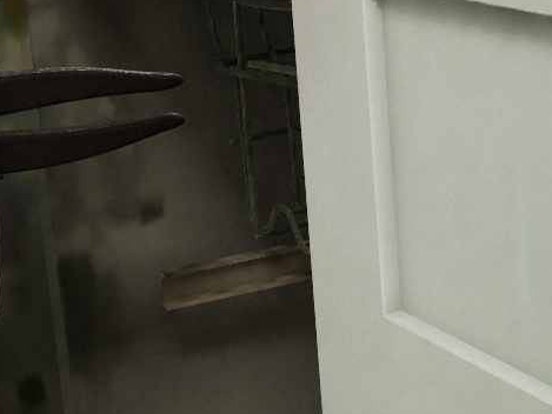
Which sits in front relative to the camera, the point at (54, 301) or the point at (493, 224)? Answer: point at (493, 224)
Checking: how far is the dishwasher rack at pixel (250, 186) from my camera right now in inches? Just the number. Answer: 41.8
Tell me the distance between the camera and the point at (53, 300). (Unit: inches) Just the number. Answer: 45.2
